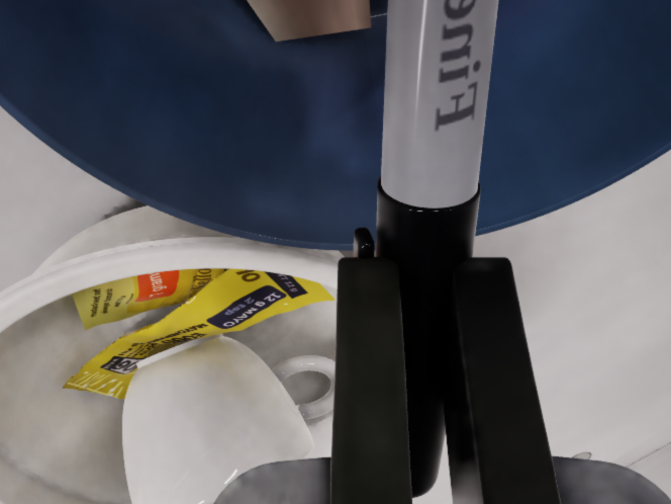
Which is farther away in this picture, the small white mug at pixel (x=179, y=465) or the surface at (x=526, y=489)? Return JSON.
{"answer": "small white mug at pixel (x=179, y=465)"}
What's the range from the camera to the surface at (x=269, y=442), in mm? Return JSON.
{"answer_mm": 245}
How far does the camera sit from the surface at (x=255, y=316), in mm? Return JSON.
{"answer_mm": 251}
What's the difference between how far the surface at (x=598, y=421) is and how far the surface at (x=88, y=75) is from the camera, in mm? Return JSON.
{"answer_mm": 225}
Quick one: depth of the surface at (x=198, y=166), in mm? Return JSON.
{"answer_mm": 169}
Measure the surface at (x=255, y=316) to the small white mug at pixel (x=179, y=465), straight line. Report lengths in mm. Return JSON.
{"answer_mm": 51}
